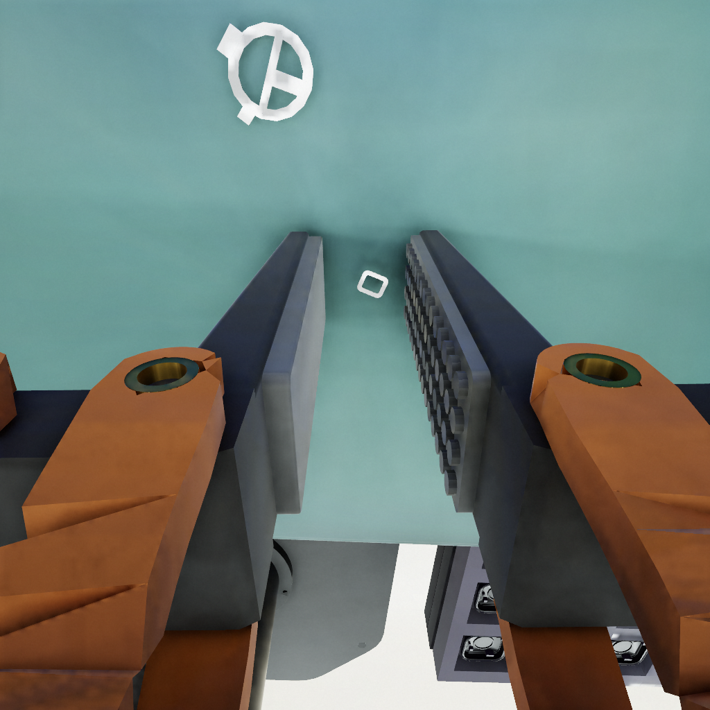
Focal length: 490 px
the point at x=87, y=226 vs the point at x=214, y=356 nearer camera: The point at x=214, y=356.
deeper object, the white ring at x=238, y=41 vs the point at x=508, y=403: The white ring at x=238, y=41.
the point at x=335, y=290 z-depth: 11.7 cm.
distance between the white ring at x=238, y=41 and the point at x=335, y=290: 5.3 cm.
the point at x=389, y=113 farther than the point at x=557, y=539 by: 5.6 cm.
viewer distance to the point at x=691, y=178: 10.6 cm.
